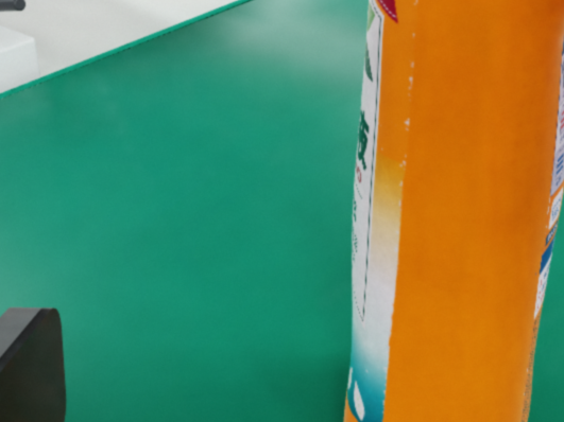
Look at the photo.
Depth reading at the orange bottle at pixel (x=466, y=230)?
A. 0.264 m
B. 0.434 m
C. 1.176 m
D. 0.714 m
A. 0.264 m
What's the camera's distance to pixel (x=336, y=236)?
A. 0.498 m
B. 0.347 m
A. 0.498 m
camera distance: pixel (x=431, y=231) less than pixel (x=257, y=143)?
A. Yes
B. No
A. Yes
For pixel (x=539, y=394) and pixel (x=224, y=93), which is farther from the camera?
A. pixel (x=224, y=93)
B. pixel (x=539, y=394)
A. pixel (x=224, y=93)
Checking: how far is pixel (x=459, y=14) from my camera right now?
A. 0.232 m
B. 0.112 m
C. 0.479 m
D. 0.989 m
A. 0.232 m
How far away does pixel (x=400, y=4) sit from the point where this was shot?
A. 0.065 m
B. 0.239 m
C. 0.125 m
D. 0.034 m
B. 0.239 m
